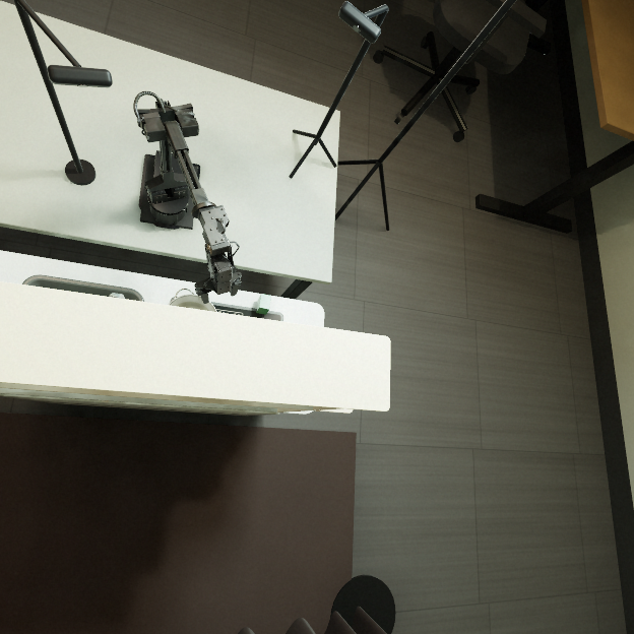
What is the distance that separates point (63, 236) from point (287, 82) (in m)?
1.355

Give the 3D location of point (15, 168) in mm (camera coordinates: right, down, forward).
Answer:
(-755, -373, 1013)

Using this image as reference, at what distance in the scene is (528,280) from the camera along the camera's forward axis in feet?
7.007

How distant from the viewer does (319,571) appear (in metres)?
1.438

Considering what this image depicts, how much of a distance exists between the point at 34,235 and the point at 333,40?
5.561 feet

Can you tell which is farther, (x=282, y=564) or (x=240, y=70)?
(x=240, y=70)

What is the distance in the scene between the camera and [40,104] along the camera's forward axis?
1069mm

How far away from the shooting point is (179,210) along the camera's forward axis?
1.044 metres

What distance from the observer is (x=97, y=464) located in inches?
50.72

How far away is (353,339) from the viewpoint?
642 mm

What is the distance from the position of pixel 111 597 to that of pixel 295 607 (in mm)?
594

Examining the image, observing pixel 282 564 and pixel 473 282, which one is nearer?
pixel 282 564

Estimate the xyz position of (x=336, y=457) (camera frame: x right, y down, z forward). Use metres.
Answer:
(0.077, 0.547, 1.557)

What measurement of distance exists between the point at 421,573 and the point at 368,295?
113.8 cm

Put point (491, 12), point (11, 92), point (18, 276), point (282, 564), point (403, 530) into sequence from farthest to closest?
point (491, 12) > point (403, 530) > point (282, 564) > point (11, 92) > point (18, 276)

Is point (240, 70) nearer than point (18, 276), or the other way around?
point (18, 276)

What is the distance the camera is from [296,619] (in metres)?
1.376

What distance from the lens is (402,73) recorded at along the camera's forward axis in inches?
85.79

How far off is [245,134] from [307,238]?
1.241 ft

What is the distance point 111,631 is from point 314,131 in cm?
168.6

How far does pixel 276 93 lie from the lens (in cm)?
133.3

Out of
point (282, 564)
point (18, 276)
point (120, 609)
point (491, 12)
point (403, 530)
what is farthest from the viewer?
point (491, 12)

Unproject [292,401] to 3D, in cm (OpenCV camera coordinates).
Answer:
(-3.6, 12.4, 58.6)
